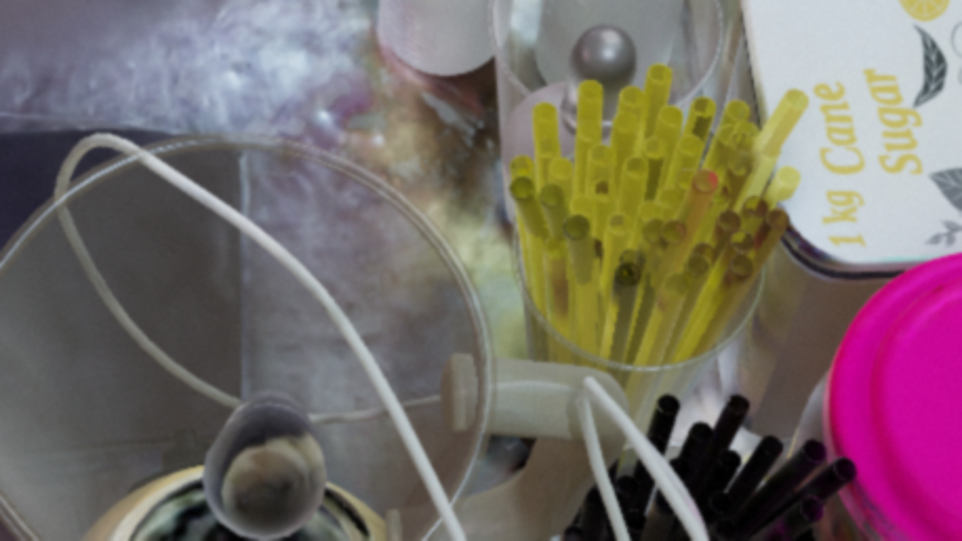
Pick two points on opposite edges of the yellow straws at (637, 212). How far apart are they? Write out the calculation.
Actual size ≈ 10.3 cm
Endpoints: (509, 188), (780, 239)
Size in the image = √((780 - 509)² + (239 - 188)²) = 276 px
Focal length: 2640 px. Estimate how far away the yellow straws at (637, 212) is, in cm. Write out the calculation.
Distance = focal length · actual size / size in the image = 2640 · 10.3 / 276 = 98.5 cm
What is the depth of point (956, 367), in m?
0.895
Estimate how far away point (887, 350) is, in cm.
89.8
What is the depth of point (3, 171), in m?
1.169
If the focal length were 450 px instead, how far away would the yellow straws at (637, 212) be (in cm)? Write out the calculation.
Distance = focal length · actual size / size in the image = 450 · 10.3 / 276 = 16.8 cm
